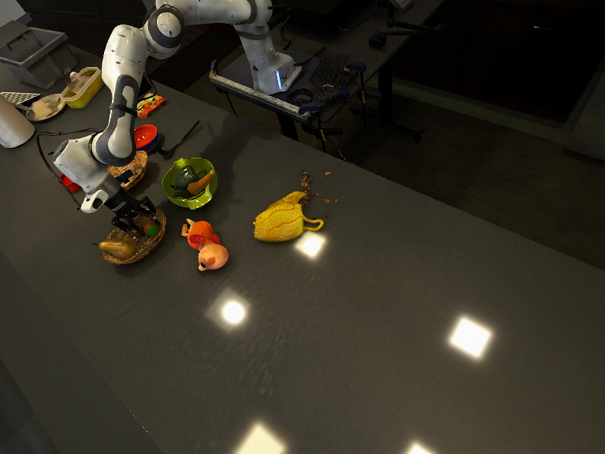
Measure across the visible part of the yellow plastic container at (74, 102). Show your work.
Physical size ≈ 23.4 cm
Edges: (68, 105), (99, 69)
Size in pixels = √((99 − 68)² + (105 − 69)²) = 48 px
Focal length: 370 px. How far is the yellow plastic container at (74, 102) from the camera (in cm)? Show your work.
Distance from the camera = focal length × physical size ÷ size in pixels = 370 × 23.4 ÷ 48 = 180.4 cm
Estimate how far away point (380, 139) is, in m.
2.544
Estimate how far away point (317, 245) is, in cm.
109.3
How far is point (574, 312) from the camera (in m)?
0.857
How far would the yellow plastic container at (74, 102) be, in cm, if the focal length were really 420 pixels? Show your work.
Distance from the camera = focal length × physical size ÷ size in pixels = 420 × 23.4 ÷ 48 = 204.8 cm
